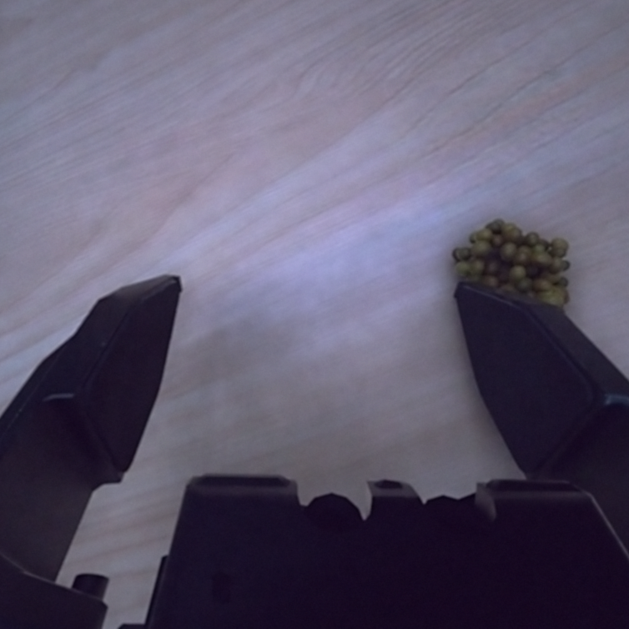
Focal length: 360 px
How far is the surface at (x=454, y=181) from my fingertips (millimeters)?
61 millimeters
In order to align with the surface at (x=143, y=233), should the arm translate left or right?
left
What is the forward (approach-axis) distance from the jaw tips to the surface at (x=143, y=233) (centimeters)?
4.0 centimeters
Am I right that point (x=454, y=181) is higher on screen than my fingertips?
yes
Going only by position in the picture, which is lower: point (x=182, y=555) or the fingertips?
point (x=182, y=555)
